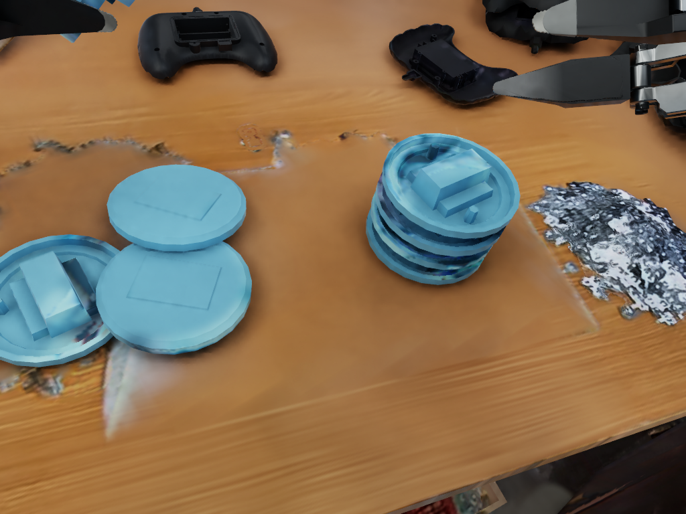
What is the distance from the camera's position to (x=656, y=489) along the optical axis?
680 millimetres

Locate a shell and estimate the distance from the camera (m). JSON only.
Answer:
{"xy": [432, 46], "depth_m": 0.525}

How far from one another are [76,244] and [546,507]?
0.993 m

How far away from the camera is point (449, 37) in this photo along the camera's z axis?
55.8cm

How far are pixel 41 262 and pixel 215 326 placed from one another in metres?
0.112

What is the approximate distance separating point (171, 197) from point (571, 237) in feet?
0.978

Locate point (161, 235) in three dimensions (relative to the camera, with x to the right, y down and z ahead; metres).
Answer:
(-0.112, -0.013, 0.326)

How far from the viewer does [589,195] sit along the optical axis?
43.9 centimetres

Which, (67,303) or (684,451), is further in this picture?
(684,451)

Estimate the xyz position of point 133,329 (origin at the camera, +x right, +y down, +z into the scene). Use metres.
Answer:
(-0.115, 0.040, 0.292)

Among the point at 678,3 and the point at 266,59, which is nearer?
the point at 678,3

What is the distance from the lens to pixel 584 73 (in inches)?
9.59

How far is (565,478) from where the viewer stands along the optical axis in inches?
41.06

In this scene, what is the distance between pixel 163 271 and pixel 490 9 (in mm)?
467

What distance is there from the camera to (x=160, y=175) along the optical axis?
0.372 m

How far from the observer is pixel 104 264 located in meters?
0.336

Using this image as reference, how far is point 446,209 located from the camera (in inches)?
12.77
